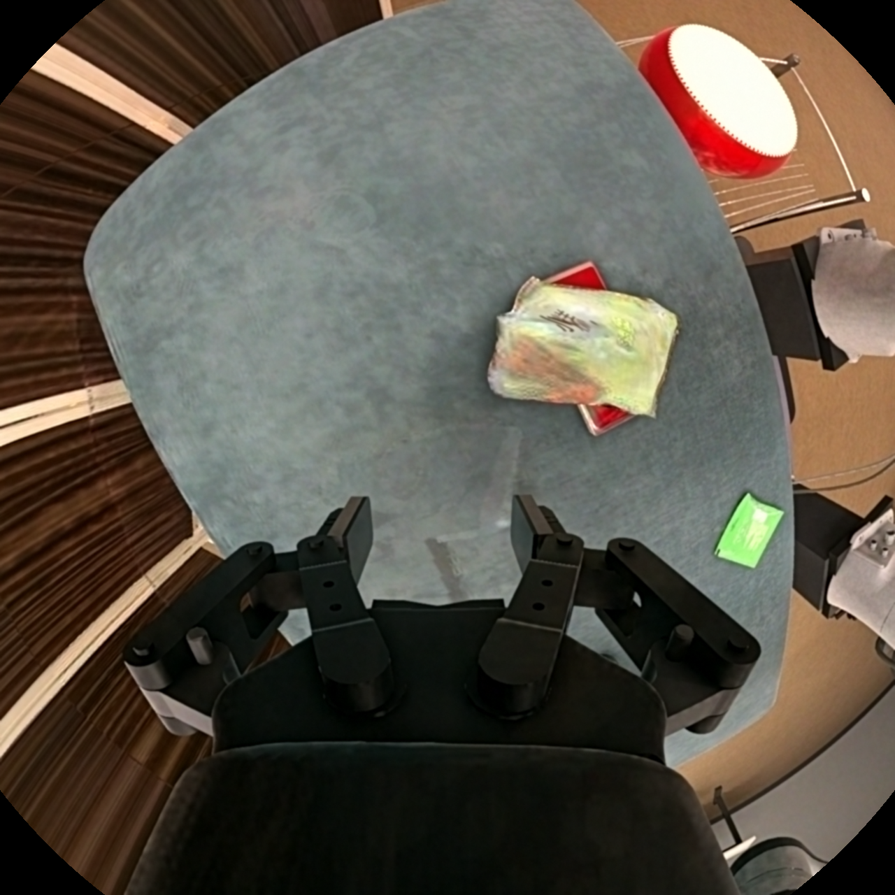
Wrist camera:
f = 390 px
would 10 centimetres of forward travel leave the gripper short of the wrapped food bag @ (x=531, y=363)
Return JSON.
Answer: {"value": true}
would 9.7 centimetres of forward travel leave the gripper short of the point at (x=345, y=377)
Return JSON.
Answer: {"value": true}
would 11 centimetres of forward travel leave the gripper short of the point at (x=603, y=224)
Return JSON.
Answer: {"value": true}
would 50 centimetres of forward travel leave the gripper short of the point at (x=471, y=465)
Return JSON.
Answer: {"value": false}
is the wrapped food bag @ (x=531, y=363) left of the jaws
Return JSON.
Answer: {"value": false}
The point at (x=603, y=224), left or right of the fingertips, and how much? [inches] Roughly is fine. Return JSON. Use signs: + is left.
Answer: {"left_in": -6}
